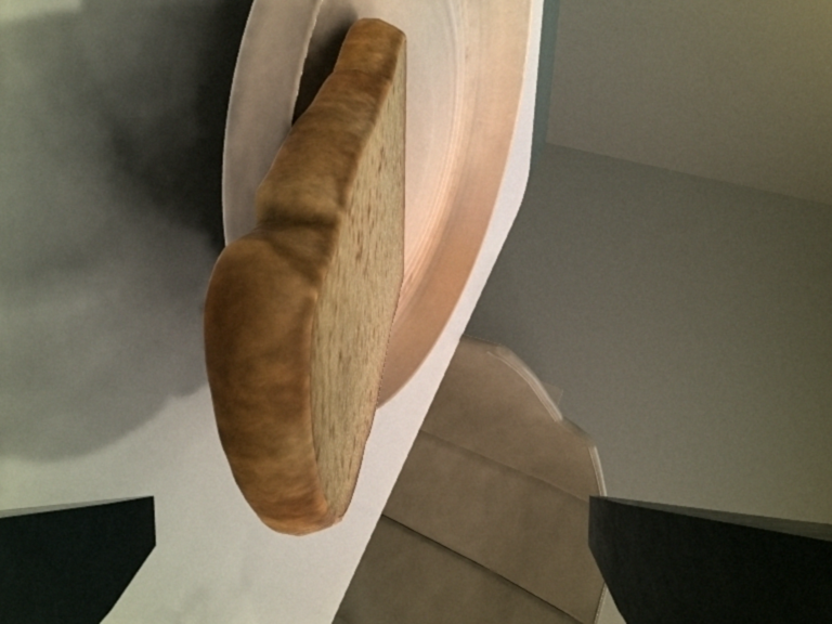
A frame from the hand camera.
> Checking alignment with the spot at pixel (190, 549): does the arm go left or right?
left
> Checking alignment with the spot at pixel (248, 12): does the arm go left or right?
left
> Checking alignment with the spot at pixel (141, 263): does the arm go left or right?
left
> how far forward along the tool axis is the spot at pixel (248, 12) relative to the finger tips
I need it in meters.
0.060
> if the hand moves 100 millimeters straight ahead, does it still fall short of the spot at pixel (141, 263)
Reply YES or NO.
NO.
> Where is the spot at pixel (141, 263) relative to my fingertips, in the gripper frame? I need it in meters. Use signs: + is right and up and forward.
[-0.068, 0.048, 0.048]
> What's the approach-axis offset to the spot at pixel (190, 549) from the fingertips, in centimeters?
10.5
